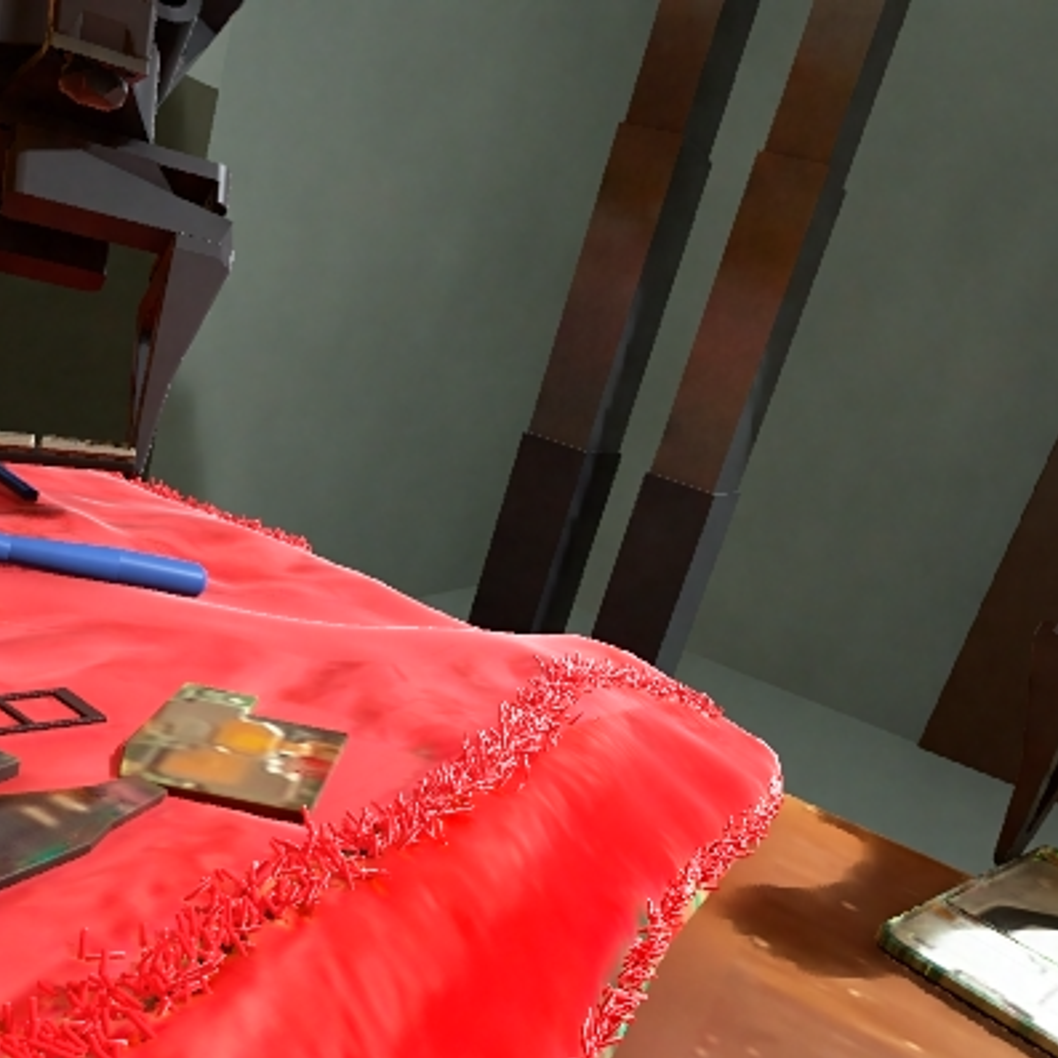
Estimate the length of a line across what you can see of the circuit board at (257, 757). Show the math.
Real size ≈ 4.1 cm
Edge pixels: (139, 727), (329, 775)
Size in the image = √((329 − 139)² + (775 − 727)²) = 196 px
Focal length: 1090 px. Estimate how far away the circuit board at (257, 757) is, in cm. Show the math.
Distance from the camera = focal length × real size / size in the image = 1090 × 4.1 / 196 = 22.8 cm
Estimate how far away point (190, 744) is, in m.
0.22
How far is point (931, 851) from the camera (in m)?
1.96
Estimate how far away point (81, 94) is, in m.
0.29
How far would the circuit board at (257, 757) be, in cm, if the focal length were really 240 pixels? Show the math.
Distance from the camera = focal length × real size / size in the image = 240 × 4.1 / 196 = 5.0 cm
